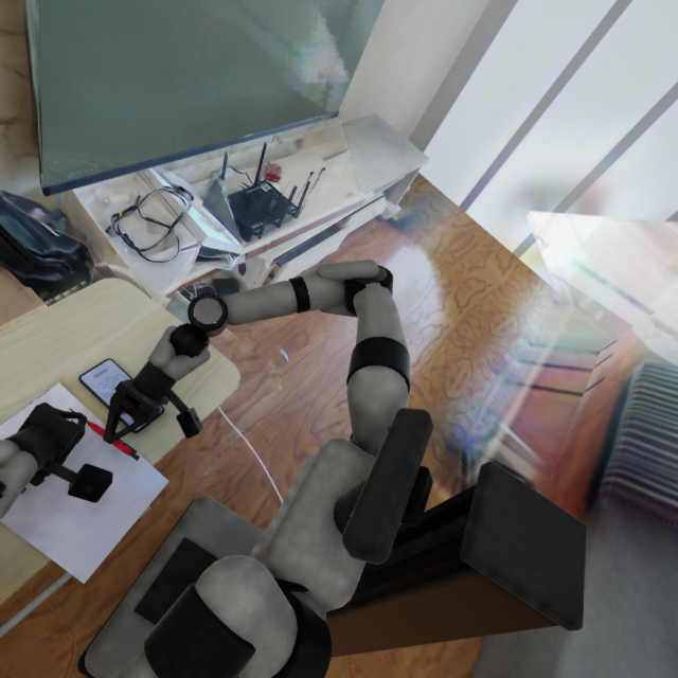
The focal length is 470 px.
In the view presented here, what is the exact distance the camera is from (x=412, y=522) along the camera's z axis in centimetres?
47.2

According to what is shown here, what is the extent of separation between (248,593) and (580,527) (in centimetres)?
34.1

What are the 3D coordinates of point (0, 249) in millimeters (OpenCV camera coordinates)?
(-743, -196, 1024)

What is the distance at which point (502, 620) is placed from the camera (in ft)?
1.57

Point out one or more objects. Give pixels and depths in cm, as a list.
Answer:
- black router (264,211): 168.7 cm

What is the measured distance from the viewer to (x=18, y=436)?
0.59 m

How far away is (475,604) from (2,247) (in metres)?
1.14

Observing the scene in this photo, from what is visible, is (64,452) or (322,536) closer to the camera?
(322,536)

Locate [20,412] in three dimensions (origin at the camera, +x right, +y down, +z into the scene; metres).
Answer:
(-0.560, 0.130, 0.822)

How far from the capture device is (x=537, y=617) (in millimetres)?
446

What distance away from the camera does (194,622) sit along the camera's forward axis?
0.41m

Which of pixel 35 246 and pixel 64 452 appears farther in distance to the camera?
pixel 35 246

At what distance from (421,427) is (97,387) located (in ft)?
2.20

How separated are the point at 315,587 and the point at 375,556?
145mm

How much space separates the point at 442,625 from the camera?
552 millimetres

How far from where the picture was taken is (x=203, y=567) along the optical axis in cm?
124.2

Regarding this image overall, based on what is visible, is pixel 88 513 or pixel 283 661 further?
pixel 88 513

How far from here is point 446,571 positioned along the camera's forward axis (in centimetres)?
48.2
